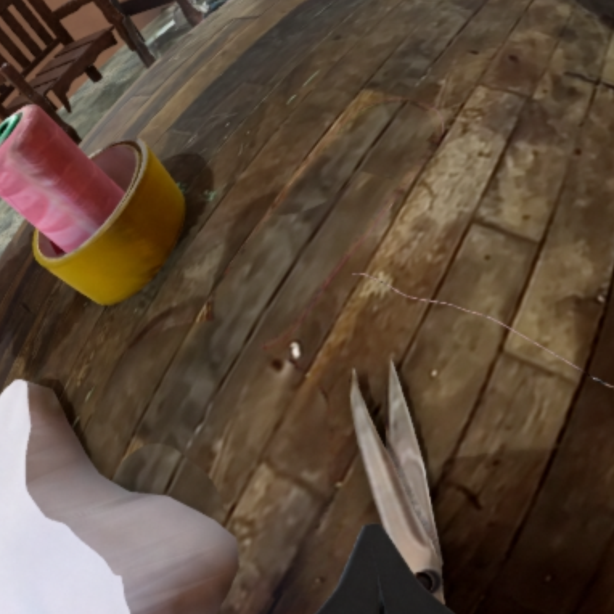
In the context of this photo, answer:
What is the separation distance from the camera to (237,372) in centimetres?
19.7

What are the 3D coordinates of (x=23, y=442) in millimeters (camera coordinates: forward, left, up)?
(188, 153, -65)

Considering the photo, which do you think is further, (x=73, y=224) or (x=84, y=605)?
(x=73, y=224)

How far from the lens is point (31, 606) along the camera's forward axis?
0.133 meters

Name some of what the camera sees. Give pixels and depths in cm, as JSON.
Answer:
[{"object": "pink thread spool", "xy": [42, 192], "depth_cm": 19.0}, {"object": "black handled scissors", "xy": [397, 502], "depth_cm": 14.2}, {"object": "yellow tape roll", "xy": [143, 240], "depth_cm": 22.7}]

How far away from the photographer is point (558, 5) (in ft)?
0.863

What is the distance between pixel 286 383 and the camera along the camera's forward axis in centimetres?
18.6

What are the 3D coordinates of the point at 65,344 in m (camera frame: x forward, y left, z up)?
(0.251, 0.157, -0.019)

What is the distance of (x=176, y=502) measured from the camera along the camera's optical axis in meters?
0.177

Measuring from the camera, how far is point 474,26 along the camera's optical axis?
270mm

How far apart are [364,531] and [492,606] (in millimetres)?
82

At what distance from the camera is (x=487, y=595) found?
12.1 centimetres

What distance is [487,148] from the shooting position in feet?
0.688

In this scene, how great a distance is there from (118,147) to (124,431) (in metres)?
0.168

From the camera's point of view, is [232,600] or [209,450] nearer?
[232,600]

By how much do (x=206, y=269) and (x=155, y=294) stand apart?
0.115 ft

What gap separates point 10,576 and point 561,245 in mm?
304
